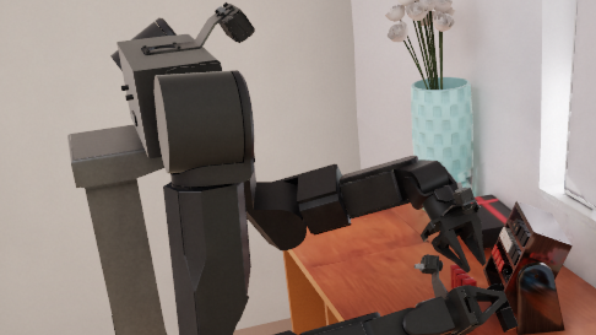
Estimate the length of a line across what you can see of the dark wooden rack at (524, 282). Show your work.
True span ≈ 25.1 cm
Opposite edges: (521, 334), (532, 206)
Span in pixels = √((532 − 521)² + (334 − 206)²) = 128 px
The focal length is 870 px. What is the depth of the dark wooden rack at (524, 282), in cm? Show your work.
Distance from the camera = focal length × true span ÷ span in pixels = 870 × 25.1 ÷ 128 = 170.6 cm
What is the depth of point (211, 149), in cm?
105.0
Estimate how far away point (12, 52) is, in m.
2.668
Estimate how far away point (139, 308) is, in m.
1.288
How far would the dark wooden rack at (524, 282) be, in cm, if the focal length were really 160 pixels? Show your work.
Distance from the camera = focal length × true span ÷ span in pixels = 160 × 25.1 ÷ 128 = 31.4 cm
